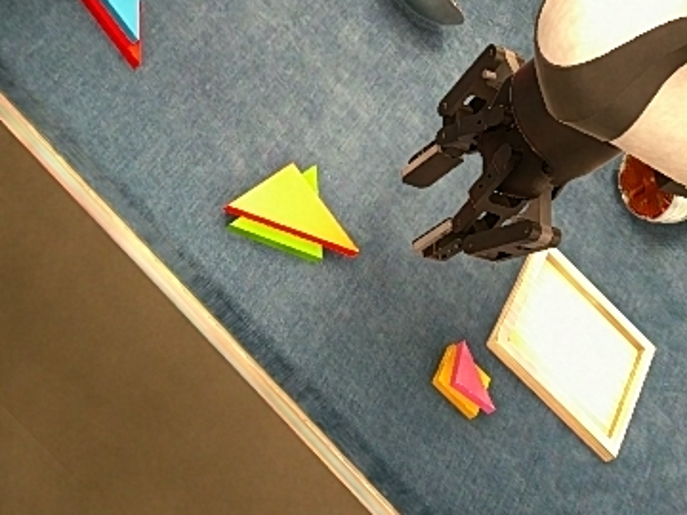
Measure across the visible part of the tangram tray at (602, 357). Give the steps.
True span ≈ 11.9 cm
Edge pixels: (513, 289), (633, 406)
Span in the image = √((633 − 513)² + (406 − 289)²) = 168 px
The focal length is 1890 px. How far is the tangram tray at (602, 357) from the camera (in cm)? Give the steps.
Distance = focal length × true span / span in the image = 1890 × 11.9 / 168 = 133.9 cm
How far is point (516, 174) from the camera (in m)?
1.107
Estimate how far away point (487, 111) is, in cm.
112.7
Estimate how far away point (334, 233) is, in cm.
116.6
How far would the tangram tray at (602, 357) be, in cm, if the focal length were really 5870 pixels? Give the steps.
Distance = focal length × true span / span in the image = 5870 × 11.9 / 168 = 415.8 cm
